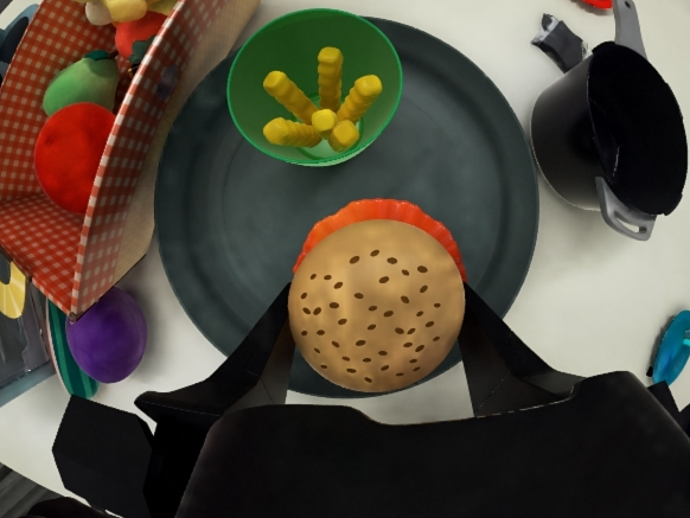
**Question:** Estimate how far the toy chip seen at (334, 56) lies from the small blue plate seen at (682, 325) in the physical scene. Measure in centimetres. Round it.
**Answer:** 45

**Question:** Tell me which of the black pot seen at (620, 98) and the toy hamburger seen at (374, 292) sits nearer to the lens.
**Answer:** toy hamburger

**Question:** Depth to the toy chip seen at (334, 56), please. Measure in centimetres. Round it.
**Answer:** 14

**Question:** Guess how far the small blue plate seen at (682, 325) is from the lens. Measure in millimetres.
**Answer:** 209

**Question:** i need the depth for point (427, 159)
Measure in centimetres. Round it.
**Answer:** 20

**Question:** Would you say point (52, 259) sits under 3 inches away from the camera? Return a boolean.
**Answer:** false

